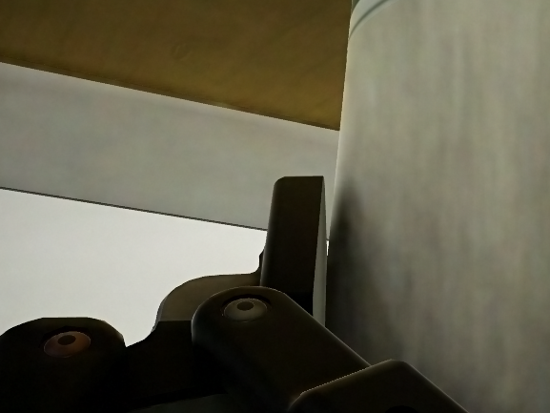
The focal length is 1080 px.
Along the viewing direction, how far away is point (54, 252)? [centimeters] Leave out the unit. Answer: 35.1
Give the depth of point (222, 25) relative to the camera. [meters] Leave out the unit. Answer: 0.521
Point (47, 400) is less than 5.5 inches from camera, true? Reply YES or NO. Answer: YES
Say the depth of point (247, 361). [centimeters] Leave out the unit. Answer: 10.8
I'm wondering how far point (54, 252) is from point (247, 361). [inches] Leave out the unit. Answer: 9.9
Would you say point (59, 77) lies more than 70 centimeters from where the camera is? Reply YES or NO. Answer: NO
